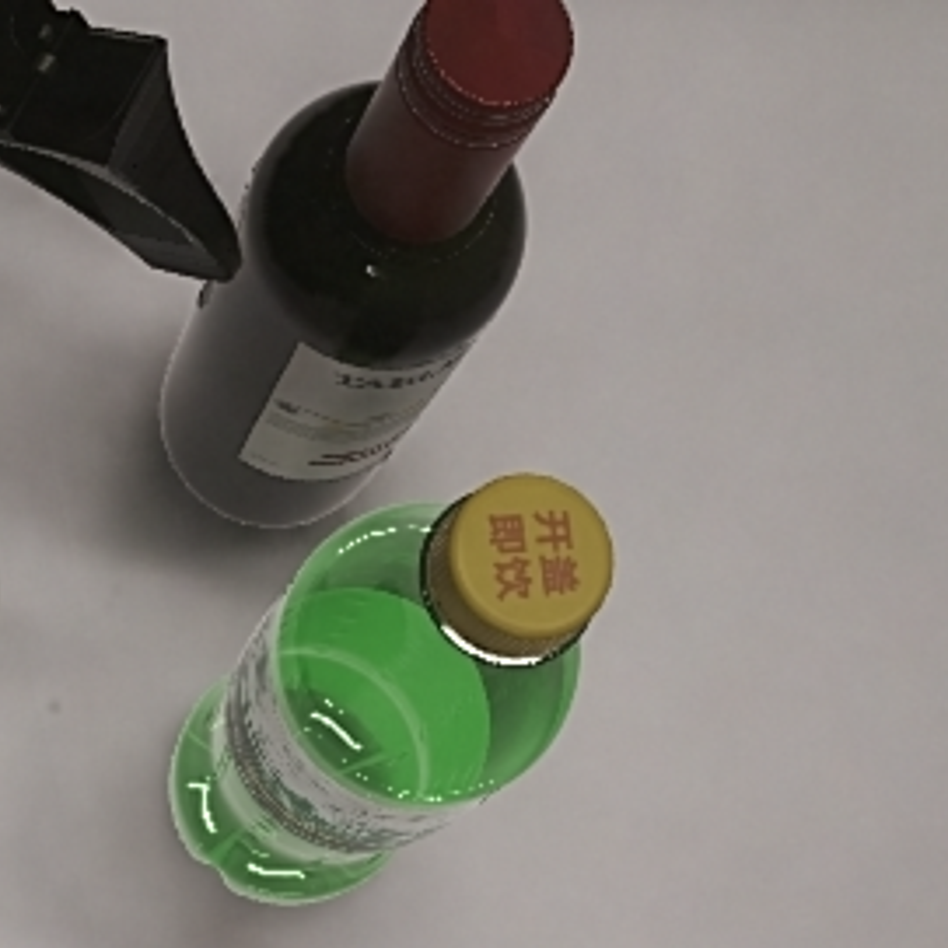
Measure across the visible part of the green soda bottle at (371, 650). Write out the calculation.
Physical span ≈ 6.0 cm
Edges: (307, 556), (476, 804)
Span in pixels = √((476 − 307)² + (804 − 556)²) = 300 px
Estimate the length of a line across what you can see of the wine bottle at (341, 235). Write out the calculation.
Physical span ≈ 6.0 cm
Edges: (244, 193), (502, 306)
Span in pixels = √((502 − 244)² + (306 − 193)²) = 282 px
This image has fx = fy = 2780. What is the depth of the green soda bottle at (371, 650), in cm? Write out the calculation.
Distance from the camera = focal length × physical span ÷ span in pixels = 2780 × 6.0 ÷ 300 = 55.6 cm
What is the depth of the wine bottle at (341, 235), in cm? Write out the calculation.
Distance from the camera = focal length × physical span ÷ span in pixels = 2780 × 6.0 ÷ 282 = 59.1 cm
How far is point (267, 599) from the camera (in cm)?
73.0
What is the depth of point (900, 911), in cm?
74.5
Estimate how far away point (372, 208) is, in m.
0.561
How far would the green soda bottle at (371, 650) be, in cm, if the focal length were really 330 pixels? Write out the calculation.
Distance from the camera = focal length × physical span ÷ span in pixels = 330 × 6.0 ÷ 300 = 6.6 cm
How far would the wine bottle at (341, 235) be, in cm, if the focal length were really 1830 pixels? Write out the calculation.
Distance from the camera = focal length × physical span ÷ span in pixels = 1830 × 6.0 ÷ 282 = 38.9 cm
